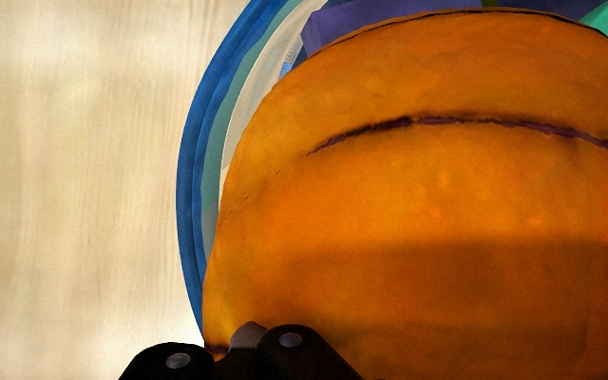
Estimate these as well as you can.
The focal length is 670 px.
Prompt: Of pixel (233, 161) and pixel (527, 331), which is a longer way from the camera?
(A) pixel (233, 161)
(B) pixel (527, 331)
Response: (A)

Prompt: Give the depth of pixel (256, 294) relative to the camera.
(A) 130 mm
(B) 200 mm
Response: (A)

Prompt: Compute the depth difference, pixel (166, 216) minus pixel (370, 72).
(A) 367 mm
(B) 191 mm
(C) 99 mm
Response: (A)

Prompt: Along the viewing direction, how far away is pixel (360, 112)?
(A) 135 mm
(B) 61 mm
(C) 13 mm
(D) 28 mm
Response: (A)

